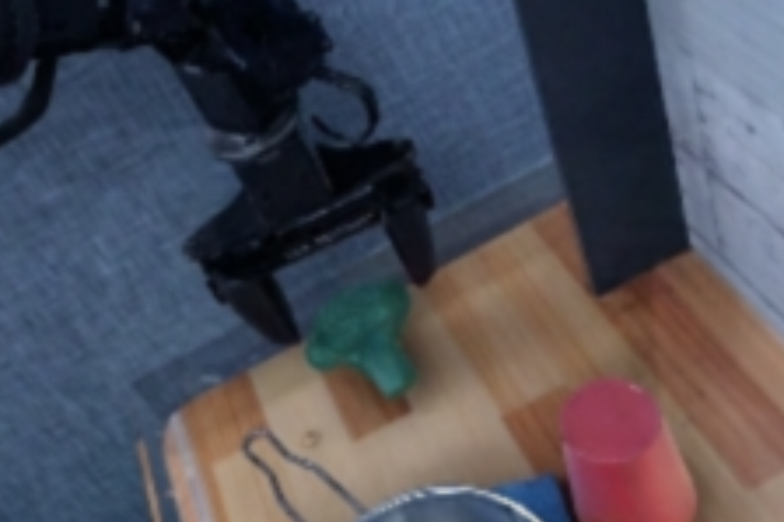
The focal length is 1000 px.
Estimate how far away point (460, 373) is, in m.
0.436
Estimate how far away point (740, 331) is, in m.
0.399
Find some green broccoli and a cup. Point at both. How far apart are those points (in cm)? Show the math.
Green broccoli: pixel (362, 331), depth ≈ 42.4 cm
Cup: pixel (624, 495), depth ≈ 33.3 cm
Gap across the image ≈ 9.0 cm
Depth gap = 42.4 - 33.3 = 9.1 cm
Straight-line distance = sqrt(gap across the image^2 + depth gap^2) = sqrt(9.0^2 + 9.1^2) = 12.8 cm
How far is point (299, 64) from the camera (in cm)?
35.7
